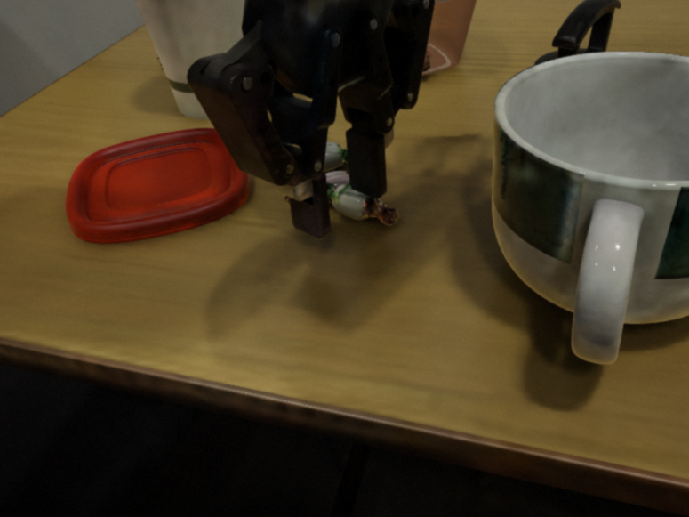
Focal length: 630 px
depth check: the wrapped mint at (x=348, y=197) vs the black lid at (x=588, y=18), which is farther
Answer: the black lid
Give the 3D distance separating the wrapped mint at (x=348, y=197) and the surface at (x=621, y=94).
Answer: 0.151 m
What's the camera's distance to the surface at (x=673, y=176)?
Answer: 0.318 m
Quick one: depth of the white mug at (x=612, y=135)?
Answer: 0.323 m
